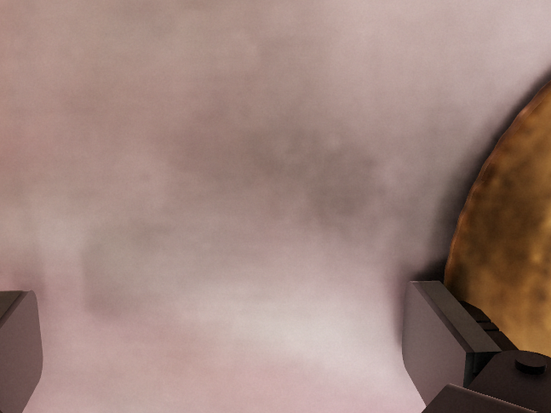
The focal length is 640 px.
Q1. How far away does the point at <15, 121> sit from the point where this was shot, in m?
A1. 0.147 m

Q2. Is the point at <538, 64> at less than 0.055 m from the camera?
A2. nope

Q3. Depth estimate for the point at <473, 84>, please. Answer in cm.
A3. 13.7 cm

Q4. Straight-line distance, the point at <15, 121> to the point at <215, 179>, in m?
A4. 0.048 m

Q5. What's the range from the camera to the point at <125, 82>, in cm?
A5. 14.3 cm

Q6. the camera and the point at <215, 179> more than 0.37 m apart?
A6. nope

